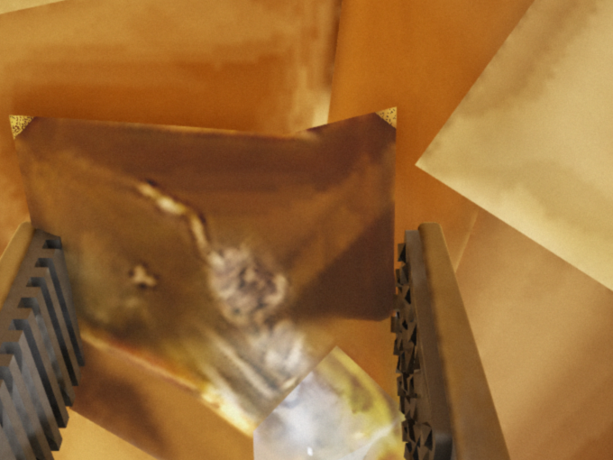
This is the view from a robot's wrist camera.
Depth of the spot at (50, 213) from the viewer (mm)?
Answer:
111 millimetres
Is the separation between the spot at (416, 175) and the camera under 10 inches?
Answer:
Yep
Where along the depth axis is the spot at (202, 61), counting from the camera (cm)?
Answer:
13.7 centimetres
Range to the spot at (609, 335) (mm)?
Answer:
119 millimetres
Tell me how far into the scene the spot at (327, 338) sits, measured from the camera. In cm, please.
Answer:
12.5 centimetres
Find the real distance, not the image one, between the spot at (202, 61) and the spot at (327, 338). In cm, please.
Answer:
5.5 centimetres
